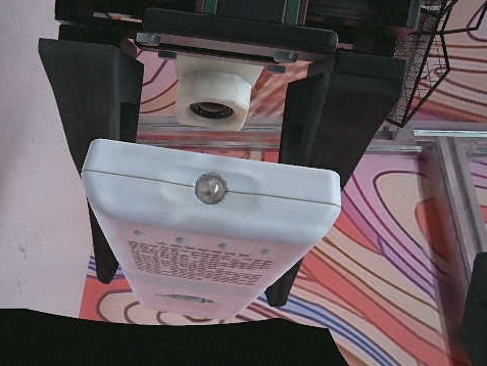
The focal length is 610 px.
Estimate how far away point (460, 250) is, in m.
0.721
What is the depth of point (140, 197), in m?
0.114
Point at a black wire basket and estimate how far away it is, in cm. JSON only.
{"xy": [429, 11], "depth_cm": 49.4}
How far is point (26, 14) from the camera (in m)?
0.447
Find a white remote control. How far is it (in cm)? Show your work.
Location: (174, 197)
Endpoints: (98, 221), (310, 250)
Span in the image = sqrt((310 - 98)**2 + (250 - 221)**2) = 214 px
Physical span ~ 4.2 cm
Distance = focal length * physical span / span in the image = 610 * 4.2 / 214 = 12.0 cm
